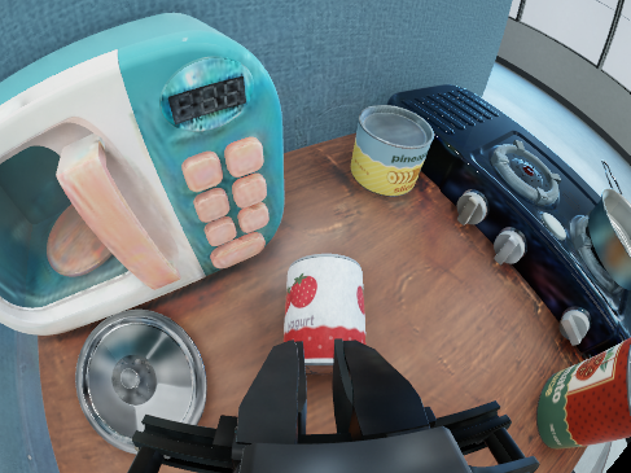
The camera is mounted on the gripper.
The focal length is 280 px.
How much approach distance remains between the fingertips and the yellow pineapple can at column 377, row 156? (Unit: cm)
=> 13.3 cm.
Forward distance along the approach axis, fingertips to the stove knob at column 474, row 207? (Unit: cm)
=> 11.2 cm.
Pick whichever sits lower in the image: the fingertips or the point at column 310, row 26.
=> The fingertips.
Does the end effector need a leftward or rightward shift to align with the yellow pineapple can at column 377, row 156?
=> Right.
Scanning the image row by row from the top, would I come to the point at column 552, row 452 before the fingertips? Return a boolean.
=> False.
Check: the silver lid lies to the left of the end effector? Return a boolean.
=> True
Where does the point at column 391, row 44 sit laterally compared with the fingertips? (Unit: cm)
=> Right: 9.1 cm.
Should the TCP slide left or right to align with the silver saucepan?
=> Right.
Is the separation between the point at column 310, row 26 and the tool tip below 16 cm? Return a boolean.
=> False
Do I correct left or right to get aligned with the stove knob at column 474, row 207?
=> Right.
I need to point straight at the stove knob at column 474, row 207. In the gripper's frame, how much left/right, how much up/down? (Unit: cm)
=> Right: 13.6 cm and up: 4.2 cm.
